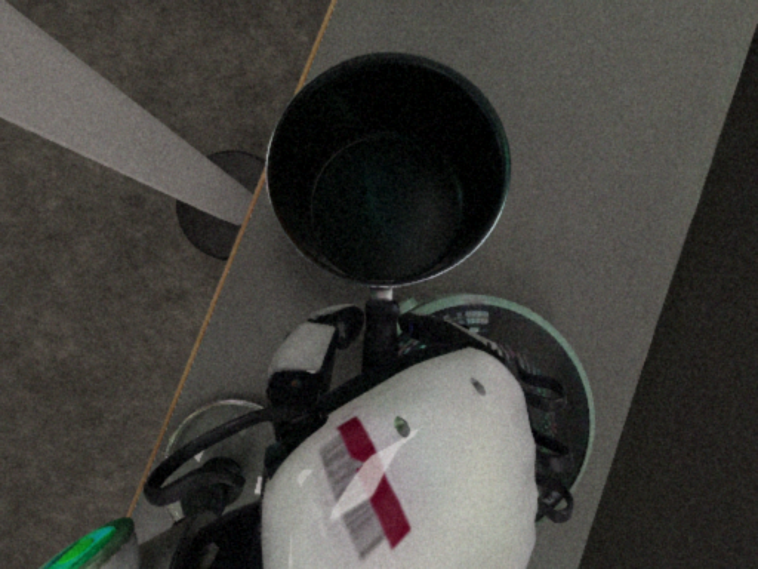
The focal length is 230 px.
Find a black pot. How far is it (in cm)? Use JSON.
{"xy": [388, 206], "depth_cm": 26.0}
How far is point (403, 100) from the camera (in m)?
0.222
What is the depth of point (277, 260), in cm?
33.0
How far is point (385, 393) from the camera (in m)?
0.072
